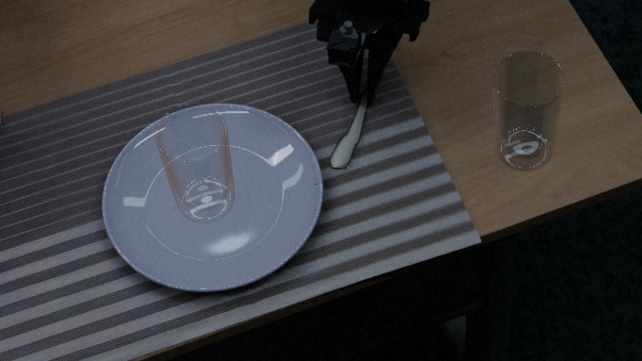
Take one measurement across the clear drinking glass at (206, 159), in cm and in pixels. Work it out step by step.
True span ≈ 5.8 cm
Edge pixels: (166, 173), (229, 152)
Span in pixels = √((229 − 166)² + (173 − 152)²) = 66 px
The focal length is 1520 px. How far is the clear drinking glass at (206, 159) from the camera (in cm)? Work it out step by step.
Depth = focal length × true span ÷ span in pixels = 1520 × 5.8 ÷ 66 = 133.6 cm
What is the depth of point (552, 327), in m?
2.102
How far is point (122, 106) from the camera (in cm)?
148.7
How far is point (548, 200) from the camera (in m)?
1.383
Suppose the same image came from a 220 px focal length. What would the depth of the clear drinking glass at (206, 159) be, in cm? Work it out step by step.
Depth = focal length × true span ÷ span in pixels = 220 × 5.8 ÷ 66 = 19.3 cm
